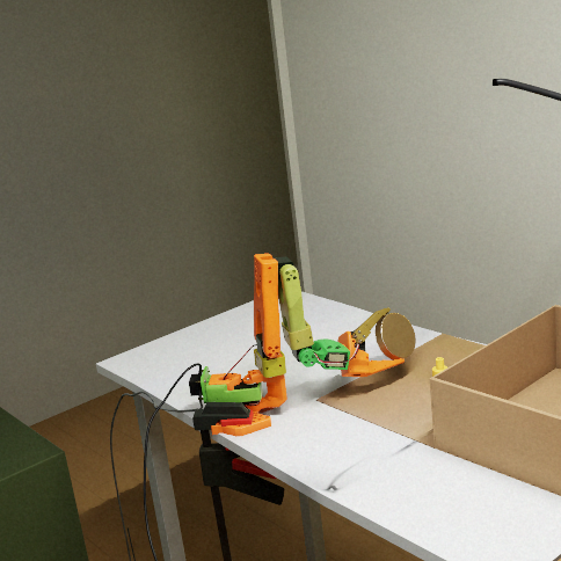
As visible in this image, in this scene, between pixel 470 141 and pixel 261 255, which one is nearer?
pixel 261 255

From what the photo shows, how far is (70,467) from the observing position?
2.788 m

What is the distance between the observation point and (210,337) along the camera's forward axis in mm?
1693

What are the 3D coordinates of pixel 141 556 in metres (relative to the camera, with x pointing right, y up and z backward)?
(-0.354, -0.707, -2.314)

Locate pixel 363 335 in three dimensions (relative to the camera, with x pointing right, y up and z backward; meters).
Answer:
(0.125, -0.083, -1.375)

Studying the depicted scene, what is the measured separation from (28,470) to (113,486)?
97.0 cm

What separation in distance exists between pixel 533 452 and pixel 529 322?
28.0 cm

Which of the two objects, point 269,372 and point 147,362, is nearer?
point 269,372

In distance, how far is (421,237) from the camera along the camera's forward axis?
84.20 inches

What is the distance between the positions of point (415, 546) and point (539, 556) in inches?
5.38

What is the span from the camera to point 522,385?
4.432ft

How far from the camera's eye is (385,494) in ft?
3.741

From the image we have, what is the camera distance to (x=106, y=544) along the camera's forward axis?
2.384 m

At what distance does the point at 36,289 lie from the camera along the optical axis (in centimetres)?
301.3

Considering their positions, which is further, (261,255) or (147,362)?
(147,362)

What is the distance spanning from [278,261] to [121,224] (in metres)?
1.960

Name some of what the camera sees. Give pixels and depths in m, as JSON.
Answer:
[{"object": "empty brown cardboard box", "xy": [532, 395], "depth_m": 1.335}, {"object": "round tin jar lid", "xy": [391, 344], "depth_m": 1.399}]

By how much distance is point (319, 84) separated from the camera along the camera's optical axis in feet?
7.250
